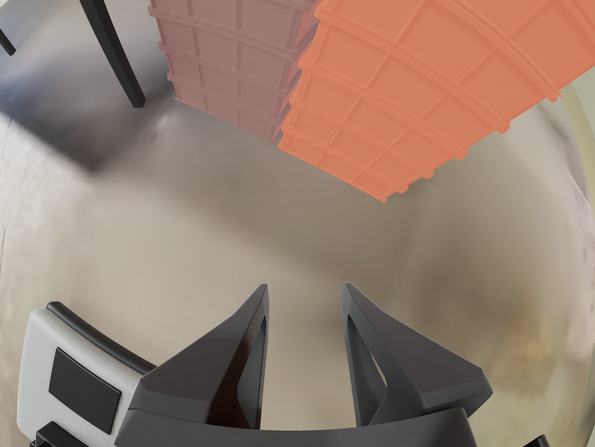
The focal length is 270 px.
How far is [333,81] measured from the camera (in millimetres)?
458

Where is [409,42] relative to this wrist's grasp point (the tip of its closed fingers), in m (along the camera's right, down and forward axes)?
(0.169, -0.309, 0.203)

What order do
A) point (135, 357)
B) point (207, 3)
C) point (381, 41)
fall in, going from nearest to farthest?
point (381, 41) < point (207, 3) < point (135, 357)

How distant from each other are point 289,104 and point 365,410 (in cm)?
73.5

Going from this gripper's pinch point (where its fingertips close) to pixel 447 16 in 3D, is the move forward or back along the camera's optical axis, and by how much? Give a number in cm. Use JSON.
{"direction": "forward", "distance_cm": 12.9}

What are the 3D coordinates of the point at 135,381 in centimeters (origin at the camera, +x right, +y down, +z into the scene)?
(-36.7, 35.8, 45.6)

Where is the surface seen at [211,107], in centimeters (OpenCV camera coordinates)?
(-26.8, -36.3, 75.7)

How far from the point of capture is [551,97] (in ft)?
0.795

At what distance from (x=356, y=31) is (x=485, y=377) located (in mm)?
447

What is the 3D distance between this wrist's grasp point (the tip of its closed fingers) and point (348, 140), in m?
0.584

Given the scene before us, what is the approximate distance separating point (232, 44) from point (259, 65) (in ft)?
0.256

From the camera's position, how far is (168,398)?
0.041m

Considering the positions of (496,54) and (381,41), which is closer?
(496,54)

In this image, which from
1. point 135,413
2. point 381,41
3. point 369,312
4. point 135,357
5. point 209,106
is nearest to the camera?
point 135,413

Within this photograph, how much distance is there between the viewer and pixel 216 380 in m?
0.049

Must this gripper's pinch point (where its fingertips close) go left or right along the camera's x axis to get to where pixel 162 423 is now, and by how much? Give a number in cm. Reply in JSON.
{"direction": "left", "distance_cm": 2.9}

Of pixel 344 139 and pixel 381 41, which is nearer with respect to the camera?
pixel 381 41

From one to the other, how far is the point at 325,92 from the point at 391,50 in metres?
0.191

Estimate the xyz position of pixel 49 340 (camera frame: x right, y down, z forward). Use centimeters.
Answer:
(-60.0, 28.3, 40.5)

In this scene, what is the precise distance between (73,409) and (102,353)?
18.9cm

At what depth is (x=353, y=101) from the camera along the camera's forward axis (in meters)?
0.502

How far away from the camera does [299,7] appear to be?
330mm

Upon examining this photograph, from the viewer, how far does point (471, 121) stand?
398 mm

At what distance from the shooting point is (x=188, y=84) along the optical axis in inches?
26.26

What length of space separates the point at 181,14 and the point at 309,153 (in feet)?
1.705

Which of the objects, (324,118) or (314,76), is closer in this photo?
(314,76)

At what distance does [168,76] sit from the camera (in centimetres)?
66.1
